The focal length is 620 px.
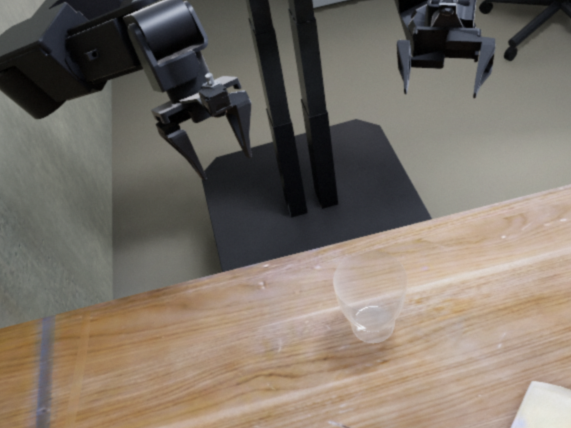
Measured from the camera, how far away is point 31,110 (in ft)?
2.96

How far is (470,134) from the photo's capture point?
7.451 ft

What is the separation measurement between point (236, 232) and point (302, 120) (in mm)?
817

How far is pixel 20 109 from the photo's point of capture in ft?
5.32

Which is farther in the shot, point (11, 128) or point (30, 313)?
point (11, 128)

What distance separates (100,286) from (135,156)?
27.67 inches

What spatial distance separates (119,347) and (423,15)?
2.701ft

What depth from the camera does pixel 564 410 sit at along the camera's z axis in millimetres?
701

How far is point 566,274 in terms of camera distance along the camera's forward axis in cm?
83.7

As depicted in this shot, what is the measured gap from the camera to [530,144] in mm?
2196

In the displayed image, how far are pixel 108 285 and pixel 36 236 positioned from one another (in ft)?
1.69

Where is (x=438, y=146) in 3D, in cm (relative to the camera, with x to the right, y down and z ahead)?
(56.3, -24.8, 225.4)

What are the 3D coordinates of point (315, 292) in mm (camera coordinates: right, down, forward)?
(43, 111, 875)

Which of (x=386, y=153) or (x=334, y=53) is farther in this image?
(x=334, y=53)

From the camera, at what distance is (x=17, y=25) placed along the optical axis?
0.88 meters

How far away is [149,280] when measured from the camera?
6.682 ft

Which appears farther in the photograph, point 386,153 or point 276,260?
point 386,153
